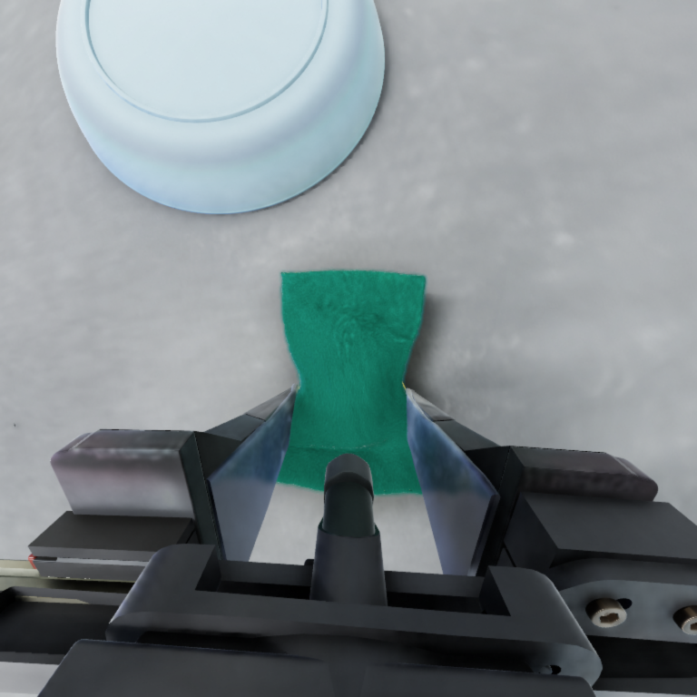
(1) What is the direct line distance between the point at (119,335) and the point at (611,414)?
a. 27.9 centimeters
b. 42.9 centimeters
Solution: a
(2) What is the direct line distance between the point at (683,173) and the point at (571,438)?
a. 31.2 centimeters
b. 16.9 centimeters
Solution: b
(3) What is the direct line distance between the point at (63,16) and the point at (385,35)?
a. 33.5 centimeters
b. 17.9 centimeters
c. 5.1 centimeters
d. 9.5 centimeters
Solution: b
(4) depth check: the point at (385,35) vs the point at (571,438), which is farther
a. the point at (571,438)
b. the point at (385,35)
Solution: b
(5) How far away from the viewer does the point at (119,335) sit?
a. 15.4 centimeters
b. 24.8 centimeters
c. 9.6 centimeters
Solution: a
(6) What depth would a depth sensor at the camera report for the point at (63,16)?
a. 27.0 centimeters
b. 14.3 centimeters
c. 96.9 centimeters
d. 51.2 centimeters
Solution: b
(7) What's the z-distance of the point at (611,414) from the camera?
a. 31.0 centimeters
b. 14.5 centimeters
c. 141.8 centimeters
d. 66.3 centimeters
Solution: b
(8) depth from camera for the point at (350,236)
a. 15.6 centimeters
b. 7.2 centimeters
Solution: a
